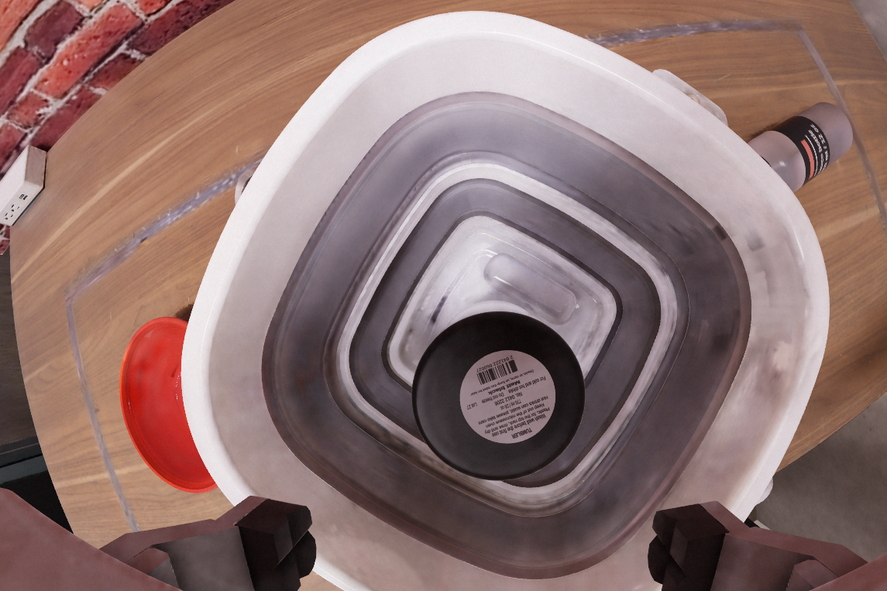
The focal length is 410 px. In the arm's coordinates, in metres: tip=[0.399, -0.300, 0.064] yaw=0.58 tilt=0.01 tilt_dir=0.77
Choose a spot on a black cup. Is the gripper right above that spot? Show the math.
Black cup: pixel (472, 403)
Spot straight below the gripper: (484, 441)
Error right in the image ≈ -0.004 m
Error up in the image ≈ 0.016 m
Image right, in the arm's axes = (cos(yaw), sin(yaw)) = (cos(0.58), sin(0.58)) = (0.836, 0.548)
Image up, in the arm's axes = (-sin(yaw), cos(yaw)) = (-0.548, 0.836)
Move = error right × image right + error up × image up = -0.004 × (0.836, 0.548) + 0.016 × (-0.548, 0.836) = (-0.012, 0.011) m
New position = tip + move = (0.399, -0.300) + (-0.012, 0.011) = (0.387, -0.289) m
Distance to move = √((-0.012)² + 0.011²) = 0.016 m
Lined up (within 0.02 m)? 0.016 < 0.02, so yes
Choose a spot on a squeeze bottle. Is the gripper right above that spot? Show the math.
Squeeze bottle: pixel (806, 155)
Spot straight below the gripper: (484, 441)
Error right in the image ≈ 0.288 m
Error up in the image ≈ 0.194 m
Image right, in the arm's axes = (cos(yaw), sin(yaw)) = (cos(0.58), sin(0.58)) = (0.836, 0.548)
Image up, in the arm's axes = (-sin(yaw), cos(yaw)) = (-0.548, 0.836)
Move = error right × image right + error up × image up = 0.288 × (0.836, 0.548) + 0.194 × (-0.548, 0.836) = (0.134, 0.320) m
New position = tip + move = (0.399, -0.300) + (0.134, 0.320) = (0.533, 0.020) m
Distance to move = √(0.134² + 0.320²) = 0.347 m
Lined up (within 0.02 m)? 0.347 ≥ 0.02, so no
